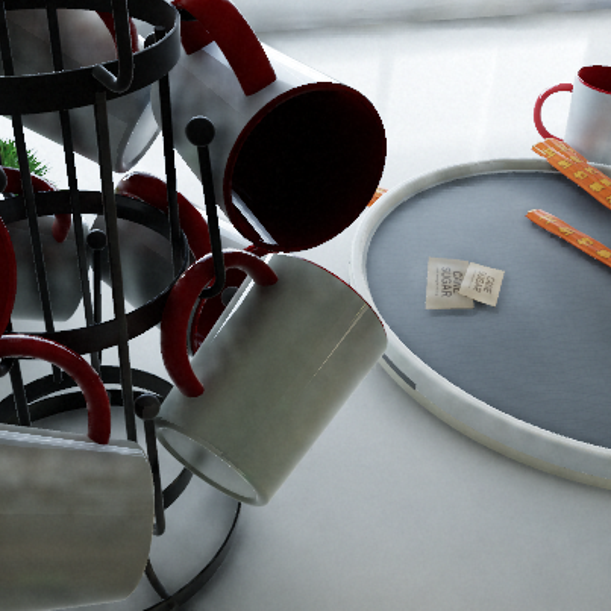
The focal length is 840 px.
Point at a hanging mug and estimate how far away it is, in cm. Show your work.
Position in the image: (288, 355)
Endpoints: (172, 457), (320, 265)
Size in pixels = sqrt((320 - 172)**2 + (457 - 265)**2) = 242 px
Physical size ~ 13.0 cm
Depth = focal length * physical size / size in pixels = 840 * 13.0 / 242 = 45.1 cm
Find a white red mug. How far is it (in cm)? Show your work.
Position in the image: (601, 115)
Endpoints: (574, 148), (607, 65)
Size in pixels = sqrt((607 - 574)**2 + (148 - 65)**2) = 89 px
Physical size ~ 10.7 cm
Depth = focal length * physical size / size in pixels = 840 * 10.7 / 89 = 101.0 cm
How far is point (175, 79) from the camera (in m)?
0.414
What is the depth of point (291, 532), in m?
0.538
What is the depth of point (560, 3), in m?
1.492
